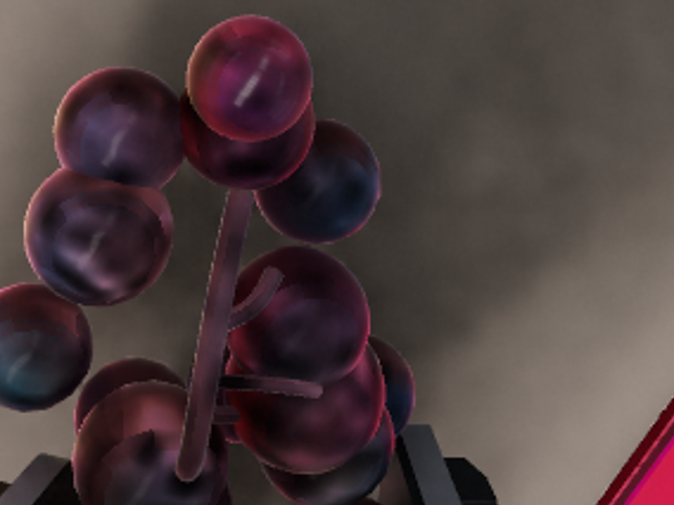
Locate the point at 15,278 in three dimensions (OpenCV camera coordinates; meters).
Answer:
(-0.059, 0.005, 0.176)

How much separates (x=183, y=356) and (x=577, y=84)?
87 mm

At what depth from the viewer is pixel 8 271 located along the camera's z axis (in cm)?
17.5

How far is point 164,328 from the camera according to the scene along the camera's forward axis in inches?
7.22

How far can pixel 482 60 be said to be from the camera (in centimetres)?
17.0

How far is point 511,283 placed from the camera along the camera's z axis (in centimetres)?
18.8

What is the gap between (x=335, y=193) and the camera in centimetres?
12.9

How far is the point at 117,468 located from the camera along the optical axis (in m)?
0.119

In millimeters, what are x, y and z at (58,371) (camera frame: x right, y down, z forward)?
(-37, 16, 128)

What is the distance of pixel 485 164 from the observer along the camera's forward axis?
178 millimetres

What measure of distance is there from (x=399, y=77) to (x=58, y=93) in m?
0.060

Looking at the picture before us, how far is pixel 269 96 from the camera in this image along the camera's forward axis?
4.37 inches

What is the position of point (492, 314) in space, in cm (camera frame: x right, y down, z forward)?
(2.9, 1.1, 19.0)

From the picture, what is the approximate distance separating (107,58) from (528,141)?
2.98 inches

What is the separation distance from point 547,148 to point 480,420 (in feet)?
0.184

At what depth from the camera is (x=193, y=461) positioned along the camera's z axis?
0.115m

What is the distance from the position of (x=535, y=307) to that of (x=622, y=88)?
0.143 ft
